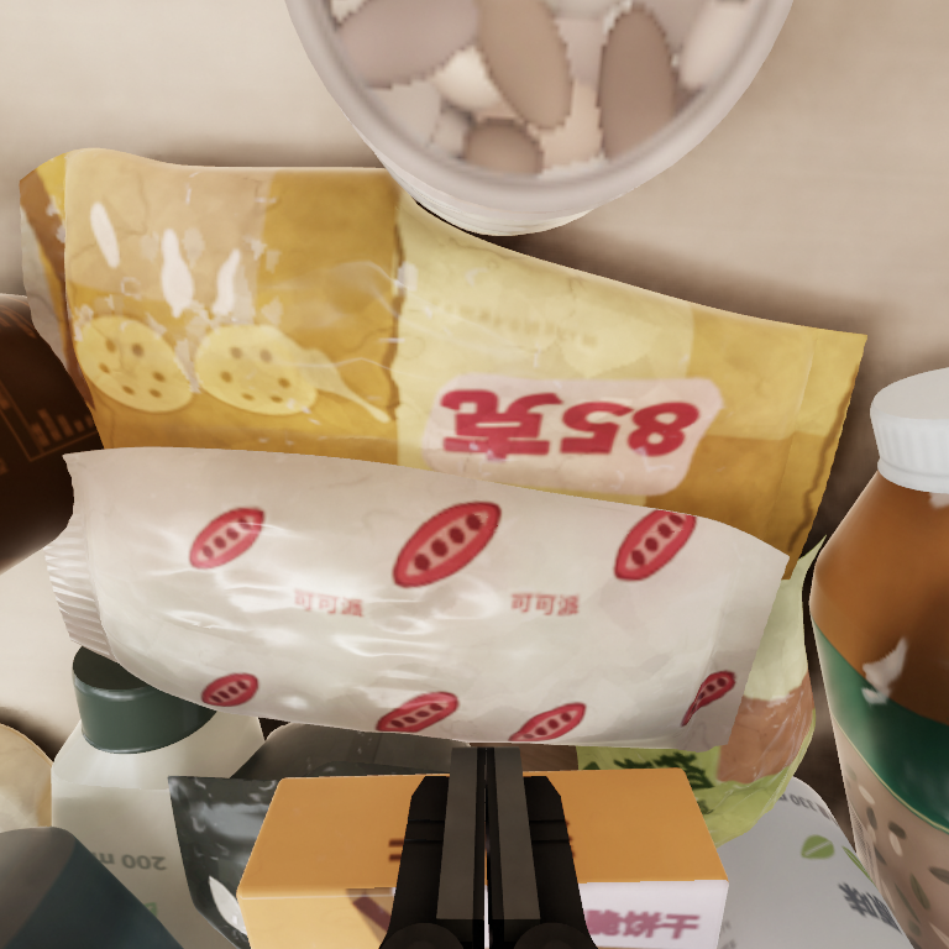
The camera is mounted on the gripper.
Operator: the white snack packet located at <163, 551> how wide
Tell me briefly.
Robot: Maybe 0.057 meters.
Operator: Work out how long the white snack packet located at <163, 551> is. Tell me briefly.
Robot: I'd put the white snack packet located at <163, 551> at 0.162 meters.
